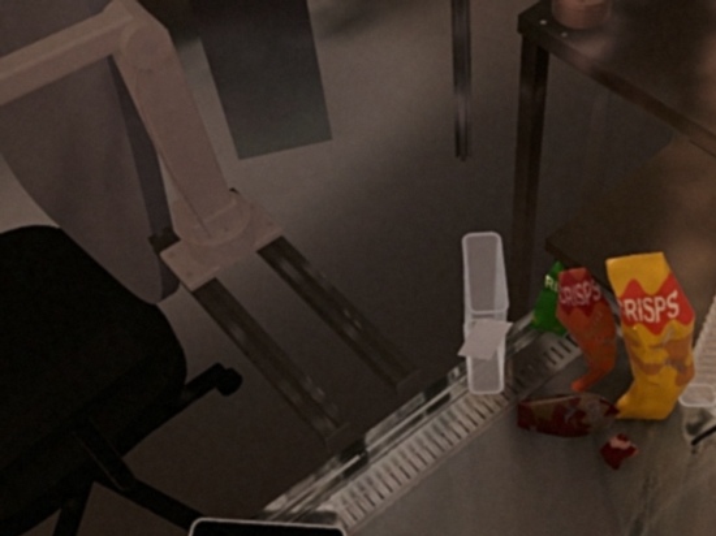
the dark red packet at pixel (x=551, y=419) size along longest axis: 97 mm.
